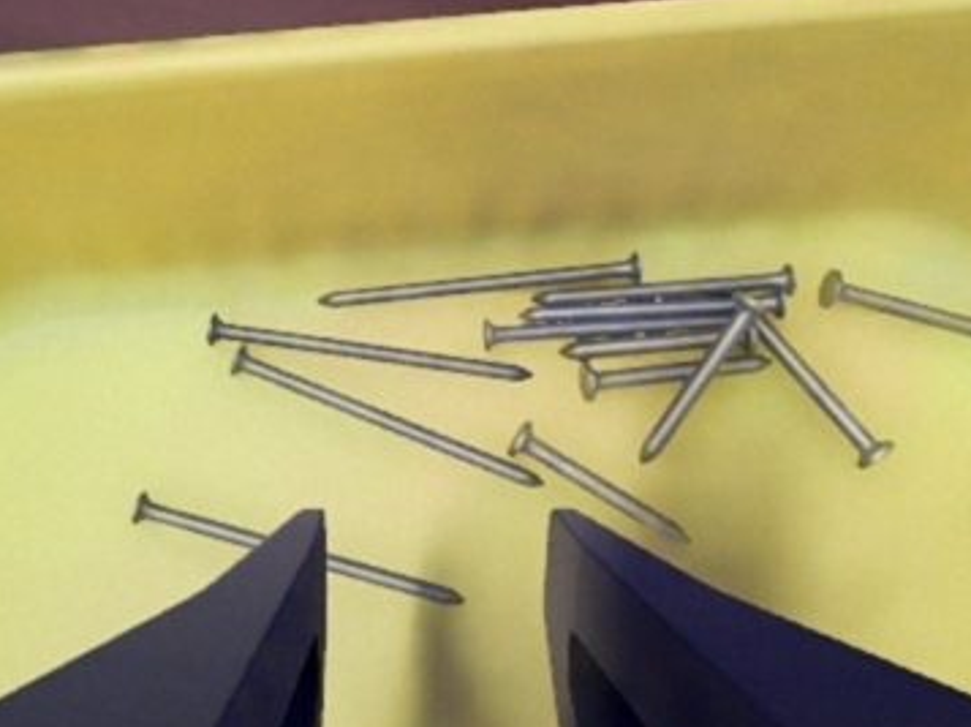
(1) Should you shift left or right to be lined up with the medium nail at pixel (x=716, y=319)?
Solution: right
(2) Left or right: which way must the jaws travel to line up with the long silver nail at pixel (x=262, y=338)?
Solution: left
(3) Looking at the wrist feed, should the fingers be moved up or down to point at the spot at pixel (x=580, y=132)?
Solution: up
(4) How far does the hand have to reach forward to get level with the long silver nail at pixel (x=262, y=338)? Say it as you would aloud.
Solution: seven centimetres
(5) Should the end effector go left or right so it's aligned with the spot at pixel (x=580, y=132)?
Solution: right
